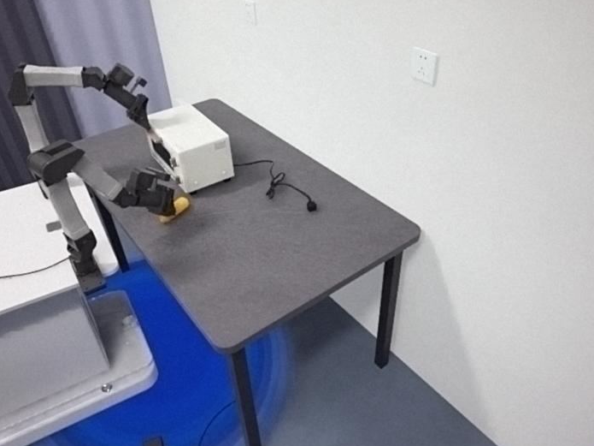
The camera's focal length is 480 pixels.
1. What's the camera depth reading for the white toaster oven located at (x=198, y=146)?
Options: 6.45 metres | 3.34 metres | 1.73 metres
1.73 metres
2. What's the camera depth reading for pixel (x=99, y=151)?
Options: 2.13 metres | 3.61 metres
2.13 metres
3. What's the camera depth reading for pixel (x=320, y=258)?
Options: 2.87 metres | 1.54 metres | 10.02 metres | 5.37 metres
1.54 metres
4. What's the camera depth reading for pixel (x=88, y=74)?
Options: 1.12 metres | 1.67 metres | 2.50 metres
1.67 metres
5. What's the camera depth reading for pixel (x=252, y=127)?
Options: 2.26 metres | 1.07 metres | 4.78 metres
2.26 metres
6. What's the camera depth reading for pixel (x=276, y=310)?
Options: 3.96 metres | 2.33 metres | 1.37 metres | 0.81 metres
1.37 metres
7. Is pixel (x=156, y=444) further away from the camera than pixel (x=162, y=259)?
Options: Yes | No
Yes
